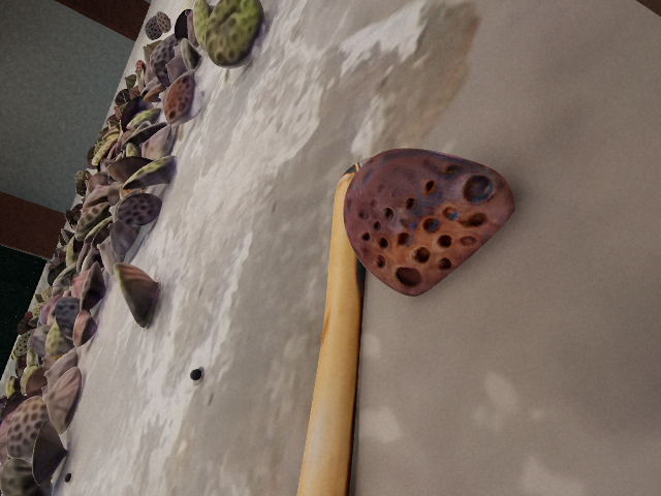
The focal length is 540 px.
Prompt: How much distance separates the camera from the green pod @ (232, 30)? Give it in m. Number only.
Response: 0.78

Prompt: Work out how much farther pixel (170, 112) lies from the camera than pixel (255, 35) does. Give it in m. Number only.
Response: 0.22

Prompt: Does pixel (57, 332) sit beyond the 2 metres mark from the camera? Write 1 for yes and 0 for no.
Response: 0

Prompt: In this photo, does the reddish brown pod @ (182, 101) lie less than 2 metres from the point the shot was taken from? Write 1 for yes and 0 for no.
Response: 1

